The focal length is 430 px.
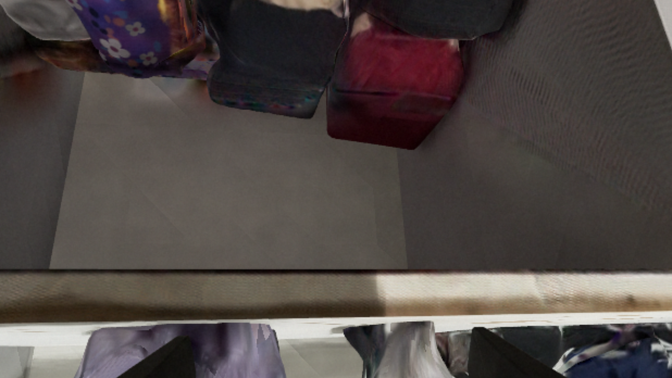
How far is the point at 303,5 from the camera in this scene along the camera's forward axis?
1.376 feet

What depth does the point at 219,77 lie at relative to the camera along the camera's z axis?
0.541 m

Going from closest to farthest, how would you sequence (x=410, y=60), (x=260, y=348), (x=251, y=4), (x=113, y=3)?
(x=260, y=348) < (x=113, y=3) < (x=251, y=4) < (x=410, y=60)

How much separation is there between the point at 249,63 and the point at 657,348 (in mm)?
486

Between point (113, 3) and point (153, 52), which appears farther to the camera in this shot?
point (153, 52)

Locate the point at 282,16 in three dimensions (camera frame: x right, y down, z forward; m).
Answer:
(-0.053, -0.169, 0.423)

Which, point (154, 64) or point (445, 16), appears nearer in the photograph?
point (445, 16)

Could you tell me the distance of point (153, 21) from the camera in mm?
414

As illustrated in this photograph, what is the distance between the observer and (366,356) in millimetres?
228

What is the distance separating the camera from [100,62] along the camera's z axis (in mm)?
537

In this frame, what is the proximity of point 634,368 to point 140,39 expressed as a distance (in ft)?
1.743

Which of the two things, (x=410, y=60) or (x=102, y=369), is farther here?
(x=410, y=60)

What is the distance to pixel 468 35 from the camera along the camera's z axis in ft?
1.330

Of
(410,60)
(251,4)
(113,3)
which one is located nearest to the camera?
(113,3)

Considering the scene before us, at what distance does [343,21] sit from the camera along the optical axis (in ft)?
1.485

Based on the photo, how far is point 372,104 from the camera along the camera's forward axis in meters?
0.511

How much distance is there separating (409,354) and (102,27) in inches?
15.77

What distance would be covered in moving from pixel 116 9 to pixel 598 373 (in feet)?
1.709

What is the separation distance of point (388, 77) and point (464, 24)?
10.3cm

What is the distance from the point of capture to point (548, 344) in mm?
353

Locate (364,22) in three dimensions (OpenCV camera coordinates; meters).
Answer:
(0.029, -0.171, 0.442)

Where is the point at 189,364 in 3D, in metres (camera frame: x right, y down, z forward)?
(-0.036, 0.043, 0.107)

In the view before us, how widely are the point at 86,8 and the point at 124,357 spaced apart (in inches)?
13.36
